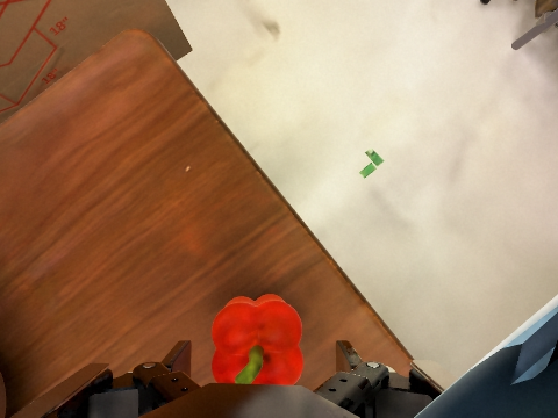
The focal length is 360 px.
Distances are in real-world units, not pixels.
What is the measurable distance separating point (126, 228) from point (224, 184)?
6.8 centimetres

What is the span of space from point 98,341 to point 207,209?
0.106 meters

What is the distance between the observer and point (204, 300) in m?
0.227

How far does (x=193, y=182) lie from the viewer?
0.755ft

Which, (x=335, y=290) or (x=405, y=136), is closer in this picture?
(x=335, y=290)

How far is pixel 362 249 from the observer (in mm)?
996

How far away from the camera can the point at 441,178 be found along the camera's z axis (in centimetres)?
101.2

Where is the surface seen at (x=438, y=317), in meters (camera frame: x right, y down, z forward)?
(0.431, 0.293, 0.993)

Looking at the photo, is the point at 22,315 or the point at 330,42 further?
the point at 330,42

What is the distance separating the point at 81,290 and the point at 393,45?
1.047 m

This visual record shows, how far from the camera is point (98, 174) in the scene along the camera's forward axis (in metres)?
0.229

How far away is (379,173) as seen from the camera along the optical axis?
1.007 m

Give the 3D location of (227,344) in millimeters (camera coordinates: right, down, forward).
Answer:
(-24, 63, 169)

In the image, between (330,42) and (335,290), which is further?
(330,42)

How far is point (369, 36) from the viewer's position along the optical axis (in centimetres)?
102.6

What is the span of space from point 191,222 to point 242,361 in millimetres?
95

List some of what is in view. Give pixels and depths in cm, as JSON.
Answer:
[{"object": "red bell pepper", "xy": [250, 359], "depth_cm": 16.2}]

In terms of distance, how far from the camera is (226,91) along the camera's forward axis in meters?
1.006
